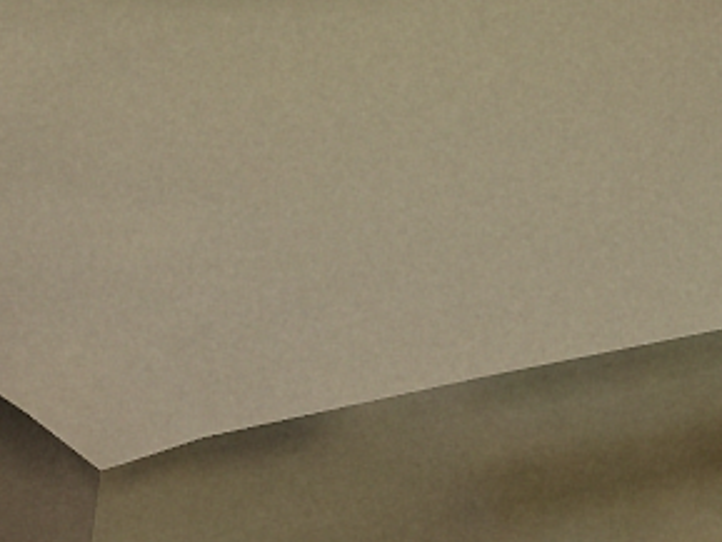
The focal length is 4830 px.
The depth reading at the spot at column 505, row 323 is forty-six centimetres.
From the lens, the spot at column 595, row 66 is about fifty-two centimetres away.
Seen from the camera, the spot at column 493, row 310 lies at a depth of forty-six centimetres.
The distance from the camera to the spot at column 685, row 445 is forty-seven centimetres.
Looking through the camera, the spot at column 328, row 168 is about forty-nine centimetres away.
